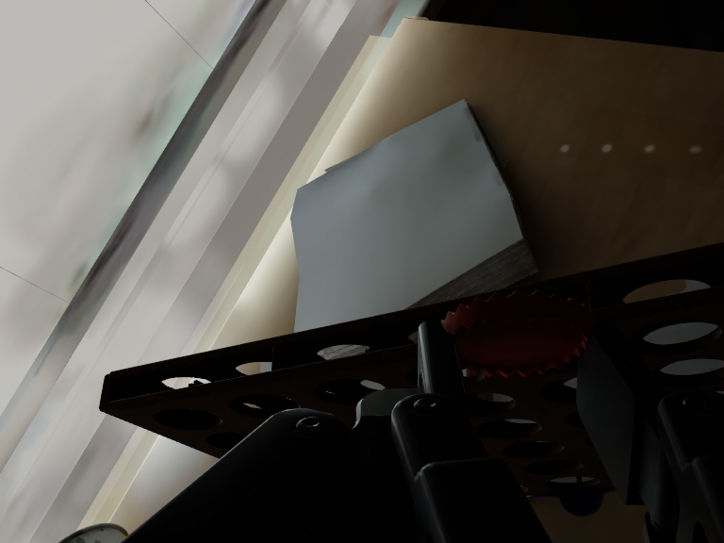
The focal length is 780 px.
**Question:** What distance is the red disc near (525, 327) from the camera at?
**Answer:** 158 mm

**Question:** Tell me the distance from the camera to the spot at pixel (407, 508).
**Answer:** 122 mm

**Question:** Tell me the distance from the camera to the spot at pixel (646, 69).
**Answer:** 536 mm

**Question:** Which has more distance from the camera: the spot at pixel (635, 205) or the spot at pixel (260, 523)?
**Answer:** The spot at pixel (635, 205)

